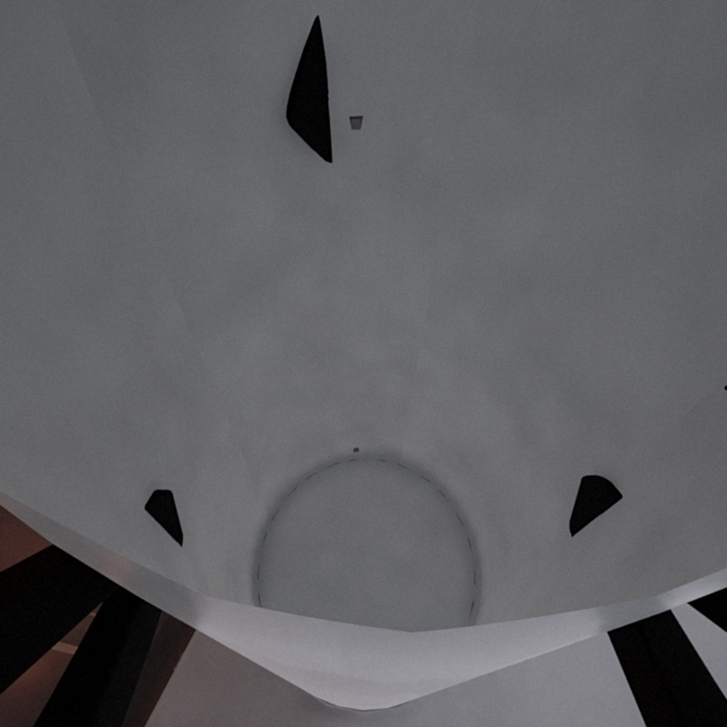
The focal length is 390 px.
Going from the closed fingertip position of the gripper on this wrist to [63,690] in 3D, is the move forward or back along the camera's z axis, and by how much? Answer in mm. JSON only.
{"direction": "back", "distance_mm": 22}

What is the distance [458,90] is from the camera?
0.254 ft

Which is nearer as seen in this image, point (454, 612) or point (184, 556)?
point (184, 556)

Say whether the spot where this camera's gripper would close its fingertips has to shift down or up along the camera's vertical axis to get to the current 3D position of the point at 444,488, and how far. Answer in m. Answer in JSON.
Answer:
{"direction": "down", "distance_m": 0.027}

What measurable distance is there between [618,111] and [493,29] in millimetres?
26

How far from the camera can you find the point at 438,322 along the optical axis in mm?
120

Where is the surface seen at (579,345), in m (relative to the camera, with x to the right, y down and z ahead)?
(0.046, -0.004, 0.084)

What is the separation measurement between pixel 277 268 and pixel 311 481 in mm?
113

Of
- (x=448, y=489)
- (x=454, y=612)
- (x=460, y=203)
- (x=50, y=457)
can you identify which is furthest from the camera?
(x=448, y=489)

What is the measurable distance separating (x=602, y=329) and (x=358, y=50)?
2.81 inches

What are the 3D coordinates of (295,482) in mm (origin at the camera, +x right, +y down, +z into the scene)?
(-31, 54, 180)

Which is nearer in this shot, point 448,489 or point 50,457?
point 50,457

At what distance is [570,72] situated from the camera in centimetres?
6.6

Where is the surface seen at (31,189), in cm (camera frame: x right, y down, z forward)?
(-4.2, -2.2, 5.0)

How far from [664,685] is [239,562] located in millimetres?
121

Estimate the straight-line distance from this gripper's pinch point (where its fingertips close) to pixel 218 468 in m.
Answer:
0.06

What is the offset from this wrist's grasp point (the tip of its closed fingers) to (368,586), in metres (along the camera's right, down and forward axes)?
(-0.001, 0.058, 0.074)

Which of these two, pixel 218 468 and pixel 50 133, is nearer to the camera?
pixel 50 133

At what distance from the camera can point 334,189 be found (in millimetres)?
94

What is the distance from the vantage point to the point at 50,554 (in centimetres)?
5.2

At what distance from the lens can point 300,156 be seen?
0.09 meters

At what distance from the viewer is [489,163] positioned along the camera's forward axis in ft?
0.28

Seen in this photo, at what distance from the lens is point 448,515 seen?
171 mm

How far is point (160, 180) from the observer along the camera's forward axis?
7.0 cm

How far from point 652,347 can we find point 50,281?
0.299 ft

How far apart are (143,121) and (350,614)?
0.525ft

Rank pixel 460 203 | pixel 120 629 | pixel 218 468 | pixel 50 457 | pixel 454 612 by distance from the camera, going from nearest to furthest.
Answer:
pixel 50 457
pixel 120 629
pixel 460 203
pixel 218 468
pixel 454 612
